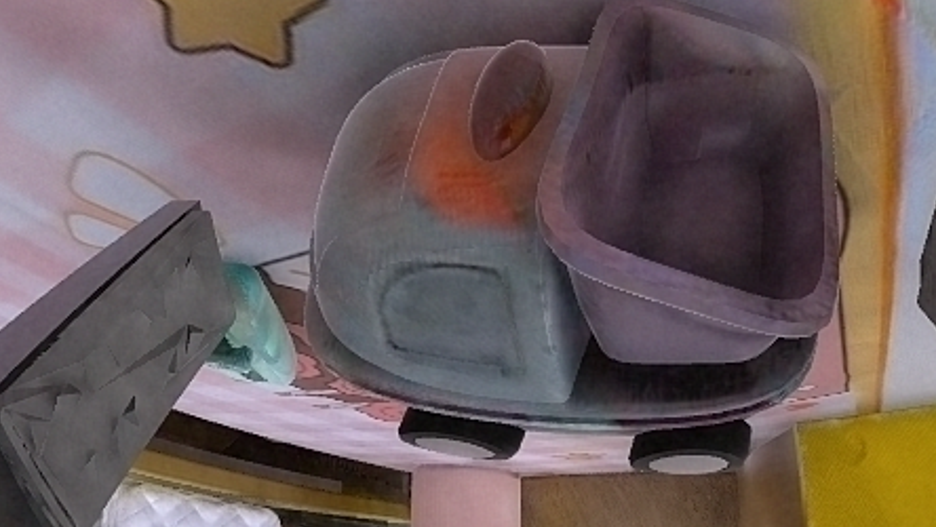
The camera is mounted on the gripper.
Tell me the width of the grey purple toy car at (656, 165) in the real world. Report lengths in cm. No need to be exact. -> 5 centimeters
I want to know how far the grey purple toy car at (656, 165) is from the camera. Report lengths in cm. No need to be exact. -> 8 centimeters
